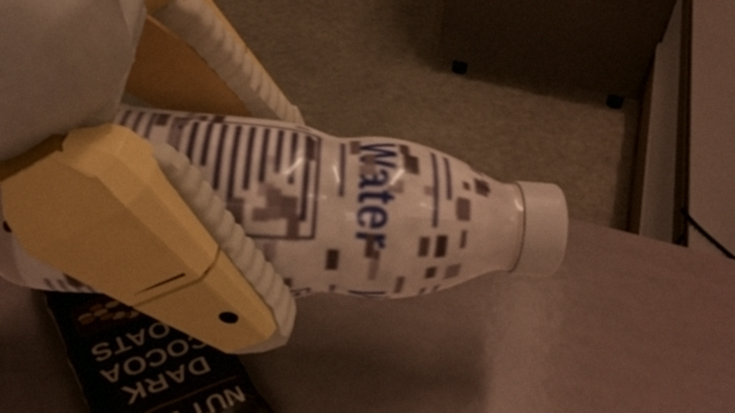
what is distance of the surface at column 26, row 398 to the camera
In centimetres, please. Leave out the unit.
29.3
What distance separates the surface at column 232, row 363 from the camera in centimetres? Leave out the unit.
29.5
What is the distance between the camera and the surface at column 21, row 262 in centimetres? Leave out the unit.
23.8
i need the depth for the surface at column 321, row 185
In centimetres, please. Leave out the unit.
24.3
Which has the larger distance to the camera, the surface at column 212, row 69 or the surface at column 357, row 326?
surface at column 357, row 326
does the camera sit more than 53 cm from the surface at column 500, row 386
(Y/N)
N
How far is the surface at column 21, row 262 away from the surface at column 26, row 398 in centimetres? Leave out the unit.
8.3
